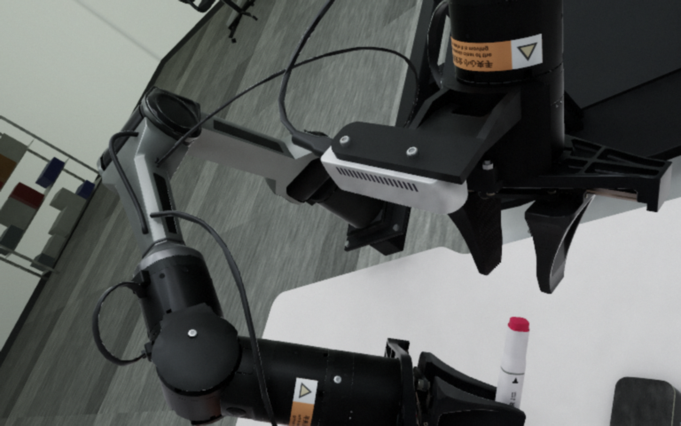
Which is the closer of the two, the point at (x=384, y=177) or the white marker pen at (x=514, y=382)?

the point at (x=384, y=177)

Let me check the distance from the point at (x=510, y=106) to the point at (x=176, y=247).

about 280 mm

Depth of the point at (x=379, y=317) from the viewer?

about 827 mm

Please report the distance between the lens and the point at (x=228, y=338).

about 393 mm

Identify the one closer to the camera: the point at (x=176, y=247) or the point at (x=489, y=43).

the point at (x=489, y=43)

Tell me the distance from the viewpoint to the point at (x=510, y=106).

about 275 mm

